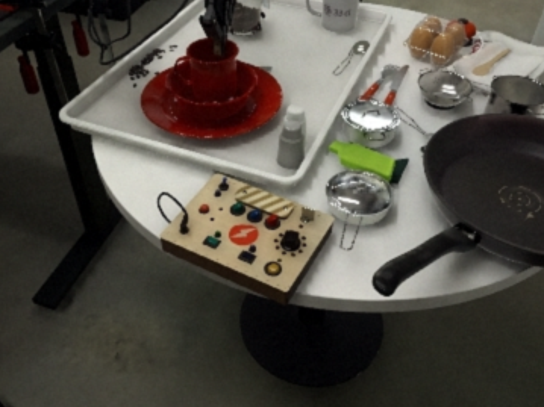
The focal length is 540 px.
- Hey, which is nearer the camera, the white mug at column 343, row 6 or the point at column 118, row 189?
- the point at column 118, row 189
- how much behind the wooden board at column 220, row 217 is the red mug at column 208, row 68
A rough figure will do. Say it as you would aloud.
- fourteen centimetres
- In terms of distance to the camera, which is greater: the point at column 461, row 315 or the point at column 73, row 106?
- the point at column 461, row 315
